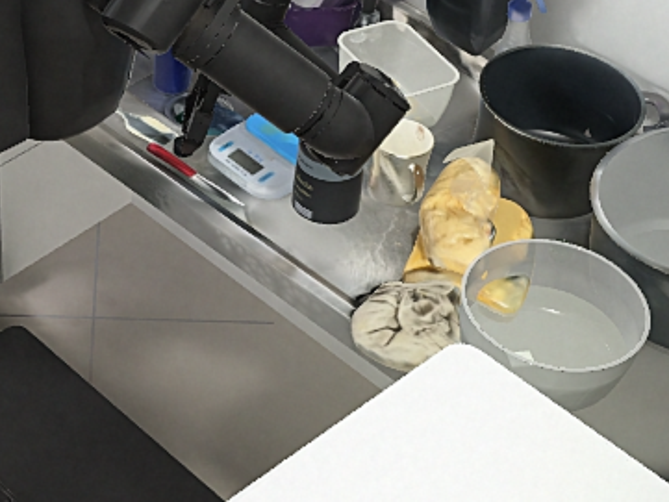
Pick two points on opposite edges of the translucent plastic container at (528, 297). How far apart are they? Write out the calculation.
Real size ≈ 23.4 cm
Edges: (472, 261), (631, 364)
Size in the image = √((631 − 472)² + (364 − 261)²) = 189 px
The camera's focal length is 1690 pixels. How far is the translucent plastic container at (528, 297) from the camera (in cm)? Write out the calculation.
Distance from the camera = focal length × real size ÷ size in the image = 1690 × 23.4 ÷ 189 = 209.2 cm
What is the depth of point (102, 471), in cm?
265.3
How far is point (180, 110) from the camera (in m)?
2.769
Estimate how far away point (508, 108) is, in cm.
248.0
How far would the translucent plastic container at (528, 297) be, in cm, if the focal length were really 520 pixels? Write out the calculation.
Distance from the camera = focal length × real size ÷ size in the image = 520 × 23.4 ÷ 189 = 64.4 cm
